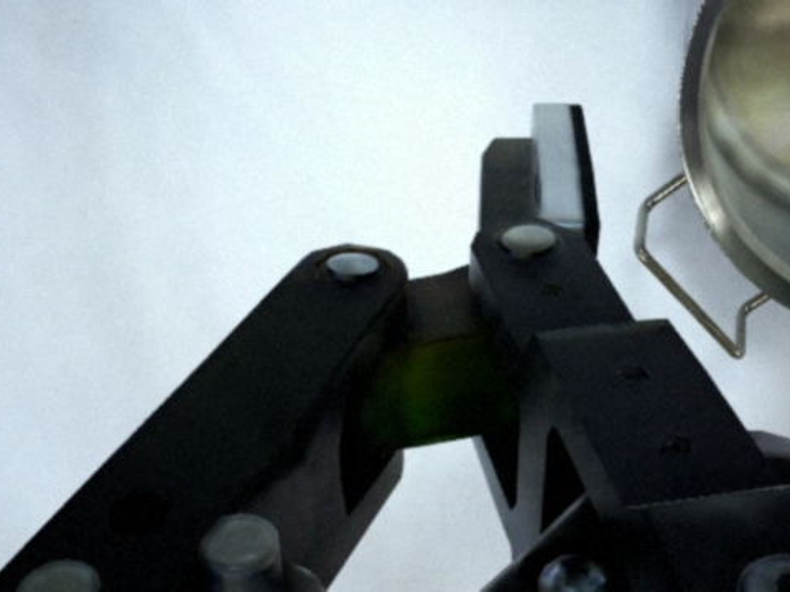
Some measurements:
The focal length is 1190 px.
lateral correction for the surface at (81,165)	left
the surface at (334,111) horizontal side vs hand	left
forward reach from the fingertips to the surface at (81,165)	7 centimetres
